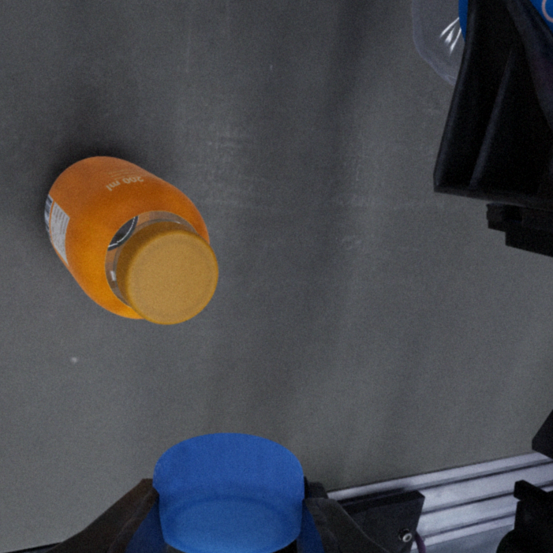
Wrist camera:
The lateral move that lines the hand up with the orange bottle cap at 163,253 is 0.028 meters left.
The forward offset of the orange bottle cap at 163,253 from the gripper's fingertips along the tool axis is 0.117 meters.
